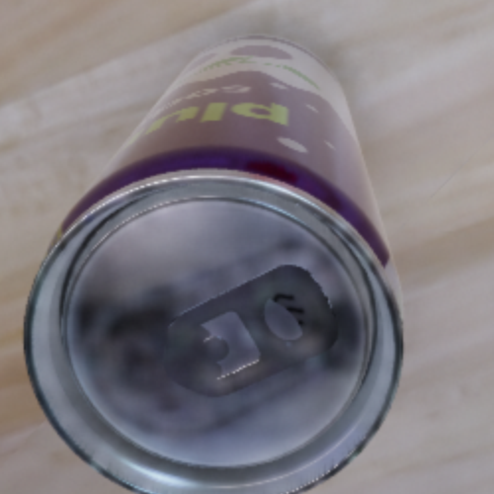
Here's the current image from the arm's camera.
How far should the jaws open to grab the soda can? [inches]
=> 2.0 inches
